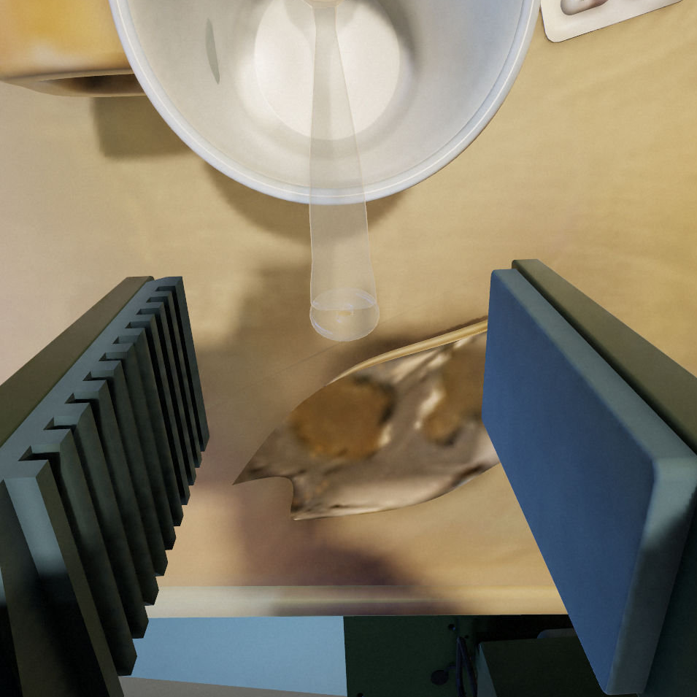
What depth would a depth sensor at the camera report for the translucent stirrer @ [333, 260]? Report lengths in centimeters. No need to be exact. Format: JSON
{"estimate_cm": 12}
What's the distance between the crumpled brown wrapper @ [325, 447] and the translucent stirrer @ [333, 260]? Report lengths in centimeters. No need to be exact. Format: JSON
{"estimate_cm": 16}
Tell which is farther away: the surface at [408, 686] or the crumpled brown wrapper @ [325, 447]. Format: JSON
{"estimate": "surface at [408, 686]"}
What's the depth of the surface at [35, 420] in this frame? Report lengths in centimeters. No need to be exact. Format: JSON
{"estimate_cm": 5}
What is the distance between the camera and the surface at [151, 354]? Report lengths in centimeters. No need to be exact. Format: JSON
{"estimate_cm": 7}
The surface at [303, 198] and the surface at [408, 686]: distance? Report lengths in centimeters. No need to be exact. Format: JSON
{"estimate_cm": 96}
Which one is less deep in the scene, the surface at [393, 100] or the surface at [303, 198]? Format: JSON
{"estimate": "surface at [303, 198]"}
